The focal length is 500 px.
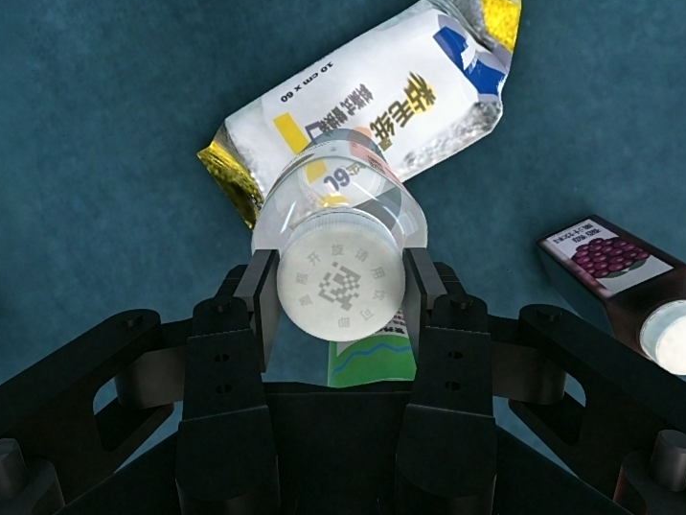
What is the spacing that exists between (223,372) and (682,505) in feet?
0.233

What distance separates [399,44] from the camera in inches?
12.41

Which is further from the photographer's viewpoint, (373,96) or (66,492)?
(373,96)

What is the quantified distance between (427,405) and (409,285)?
7.0 cm

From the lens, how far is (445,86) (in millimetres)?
329

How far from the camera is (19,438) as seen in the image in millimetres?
79

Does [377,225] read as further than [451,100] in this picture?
No

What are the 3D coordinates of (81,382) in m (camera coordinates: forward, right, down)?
(0.089, -0.047, 0.022)

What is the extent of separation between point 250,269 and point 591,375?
8.8cm

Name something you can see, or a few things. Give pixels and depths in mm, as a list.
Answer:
- dark purple grape juice bottle [626, 287]: 302 mm

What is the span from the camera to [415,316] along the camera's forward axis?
0.431 ft

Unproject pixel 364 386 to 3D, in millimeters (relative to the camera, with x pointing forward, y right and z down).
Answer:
(89, 4, 23)

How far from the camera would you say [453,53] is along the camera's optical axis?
31.7 cm

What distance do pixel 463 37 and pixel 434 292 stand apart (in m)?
0.254

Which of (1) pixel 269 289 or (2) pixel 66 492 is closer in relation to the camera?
(2) pixel 66 492

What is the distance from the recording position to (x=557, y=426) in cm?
10.4

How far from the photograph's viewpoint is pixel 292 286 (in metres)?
0.150

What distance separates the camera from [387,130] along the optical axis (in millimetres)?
342
